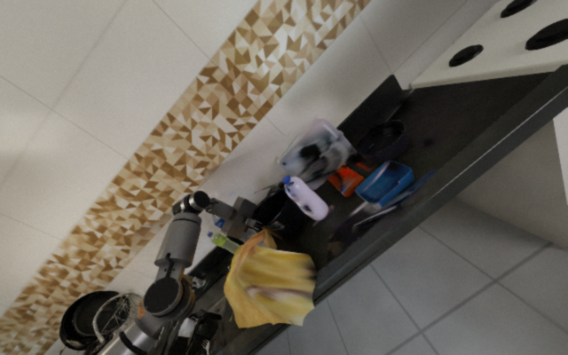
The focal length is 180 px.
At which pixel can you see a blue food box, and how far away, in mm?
[383, 188], 559 mm

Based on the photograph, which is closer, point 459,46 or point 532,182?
point 532,182

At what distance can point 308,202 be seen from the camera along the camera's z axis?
70.1cm

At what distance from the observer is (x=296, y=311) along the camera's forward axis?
1.705ft

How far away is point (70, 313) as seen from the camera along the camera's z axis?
3.193 ft

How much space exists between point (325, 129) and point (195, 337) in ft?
4.04

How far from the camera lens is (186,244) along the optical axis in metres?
0.46

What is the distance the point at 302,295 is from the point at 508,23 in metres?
1.32

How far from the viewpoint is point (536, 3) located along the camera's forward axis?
679 millimetres

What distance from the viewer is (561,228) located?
0.73m

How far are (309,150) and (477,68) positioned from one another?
0.71m

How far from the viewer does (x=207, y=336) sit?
0.92 m

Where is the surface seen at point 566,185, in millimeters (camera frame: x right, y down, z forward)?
(951, 28, 590)

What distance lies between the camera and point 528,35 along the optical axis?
0.61 m

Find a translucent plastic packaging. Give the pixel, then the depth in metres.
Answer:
(334, 147), 0.831 metres

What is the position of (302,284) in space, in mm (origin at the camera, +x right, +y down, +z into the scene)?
(58, 341, 558)

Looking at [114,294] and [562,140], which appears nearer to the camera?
[562,140]

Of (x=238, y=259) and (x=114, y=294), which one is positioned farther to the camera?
(x=114, y=294)

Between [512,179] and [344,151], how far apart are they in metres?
0.68

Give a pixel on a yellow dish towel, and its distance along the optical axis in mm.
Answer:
[280,293], 561 mm

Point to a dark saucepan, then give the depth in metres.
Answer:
[395,133], 0.747 metres
